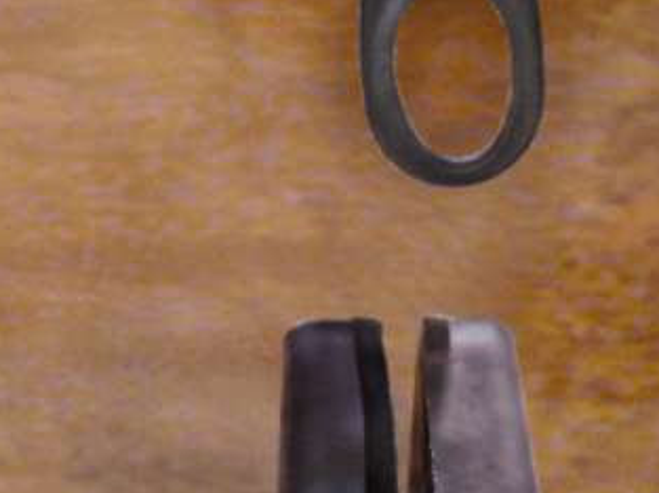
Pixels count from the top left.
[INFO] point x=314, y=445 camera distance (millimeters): 97
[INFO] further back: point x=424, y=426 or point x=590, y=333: point x=590, y=333
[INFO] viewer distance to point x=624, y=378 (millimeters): 250
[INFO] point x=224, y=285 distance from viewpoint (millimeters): 248
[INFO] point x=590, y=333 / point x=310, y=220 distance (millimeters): 47
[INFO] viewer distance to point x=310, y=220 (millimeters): 244
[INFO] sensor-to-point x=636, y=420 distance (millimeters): 252
